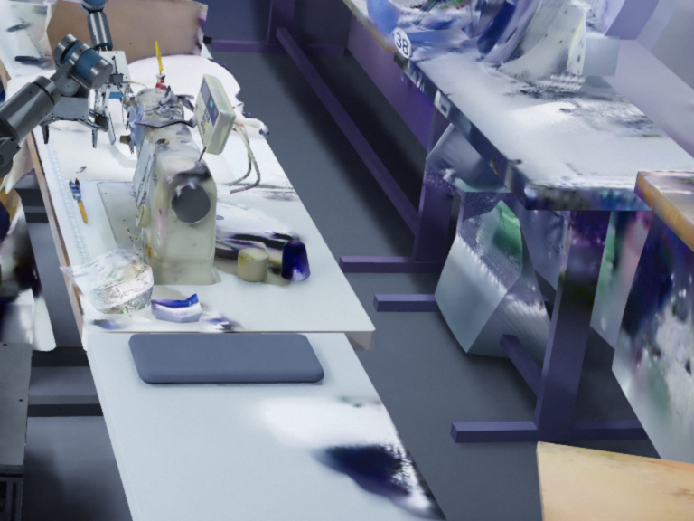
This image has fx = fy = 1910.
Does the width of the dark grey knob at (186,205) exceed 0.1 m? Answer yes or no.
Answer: no
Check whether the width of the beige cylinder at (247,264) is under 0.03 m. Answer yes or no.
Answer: no
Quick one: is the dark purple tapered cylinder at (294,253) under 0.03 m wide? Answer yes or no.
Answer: no
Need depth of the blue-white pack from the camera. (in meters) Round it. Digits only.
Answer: 3.5
